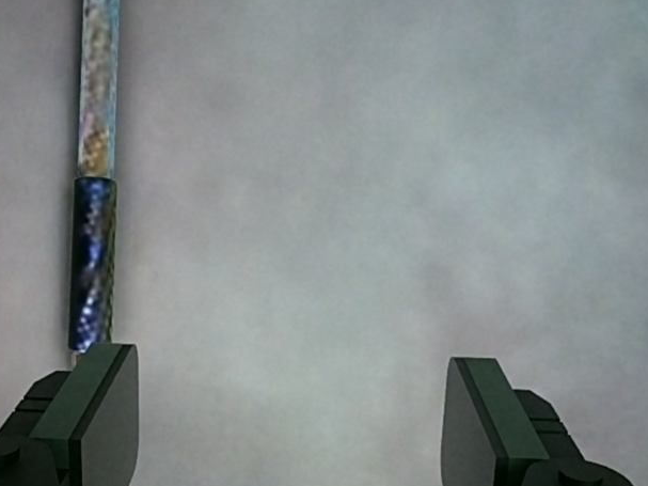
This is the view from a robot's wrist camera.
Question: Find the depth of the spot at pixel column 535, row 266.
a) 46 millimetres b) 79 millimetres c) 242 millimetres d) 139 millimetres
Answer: c

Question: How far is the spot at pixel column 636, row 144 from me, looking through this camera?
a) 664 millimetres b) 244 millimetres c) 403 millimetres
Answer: b

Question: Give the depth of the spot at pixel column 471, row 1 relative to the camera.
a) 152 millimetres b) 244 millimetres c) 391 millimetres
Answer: b

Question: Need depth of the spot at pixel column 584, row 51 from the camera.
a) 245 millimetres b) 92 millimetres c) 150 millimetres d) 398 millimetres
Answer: a

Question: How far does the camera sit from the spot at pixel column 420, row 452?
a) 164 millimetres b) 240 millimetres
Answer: b

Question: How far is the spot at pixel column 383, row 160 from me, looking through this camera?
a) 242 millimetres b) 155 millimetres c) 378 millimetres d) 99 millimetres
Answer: a

